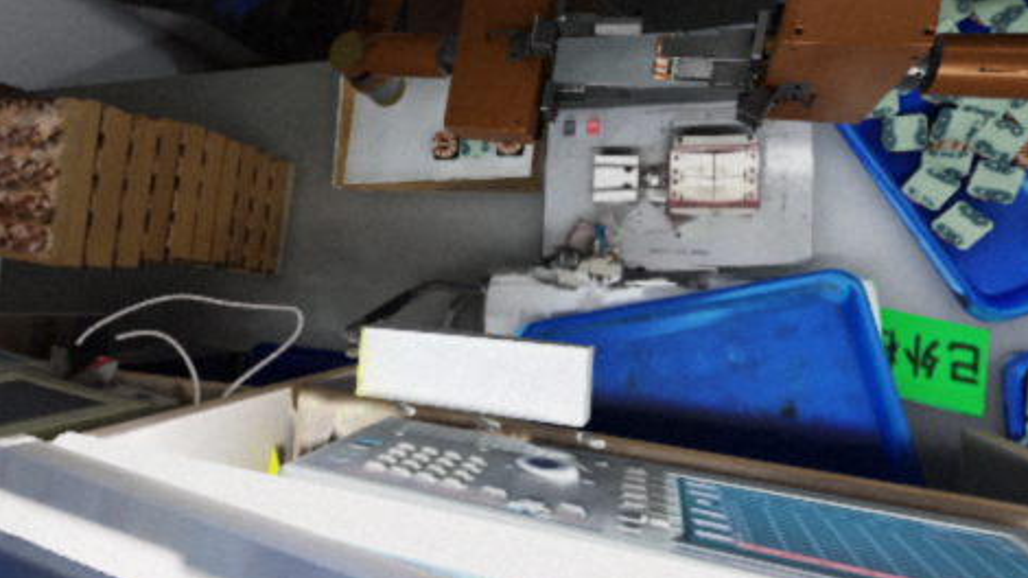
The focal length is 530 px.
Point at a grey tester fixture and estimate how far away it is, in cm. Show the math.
Location: (602, 174)
Edges: (674, 103), (679, 273)
Apparent span = √((679 - 674)² + (273 - 103)²) = 170 px
Actual span ≈ 18.7 cm
Distance = focal length × actual span / apparent span = 530 × 18.7 / 170 = 58.3 cm
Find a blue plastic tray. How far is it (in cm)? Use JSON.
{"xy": [983, 283], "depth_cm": 52.2}
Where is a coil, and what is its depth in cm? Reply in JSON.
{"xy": [1002, 145], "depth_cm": 51.3}
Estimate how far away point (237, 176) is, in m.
0.745
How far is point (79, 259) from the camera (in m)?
0.562
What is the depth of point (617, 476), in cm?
31.9
